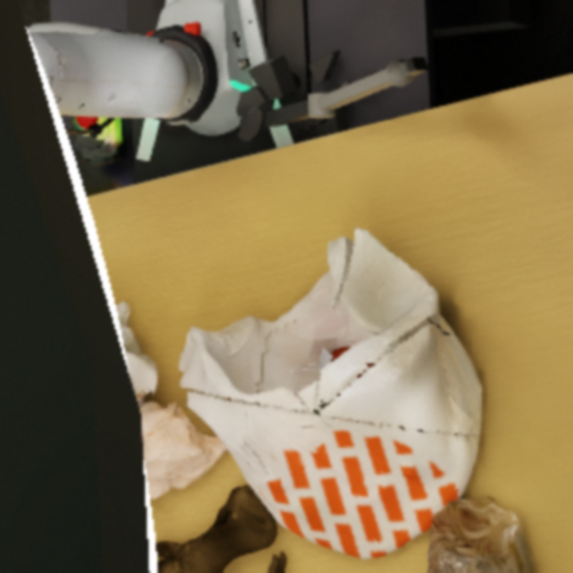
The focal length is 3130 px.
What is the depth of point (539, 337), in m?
4.161
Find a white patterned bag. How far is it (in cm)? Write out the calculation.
Position in the image: (299, 477)
Endpoints: (289, 311), (423, 531)
Size in the image = √((423 - 289)² + (531 - 311)²) = 258 px
Physical size ≈ 35.6 cm
Distance from the camera = focal length · physical size / size in the image = 3130 · 35.6 / 258 = 431.9 cm
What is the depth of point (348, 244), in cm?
420.5
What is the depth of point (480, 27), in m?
4.981
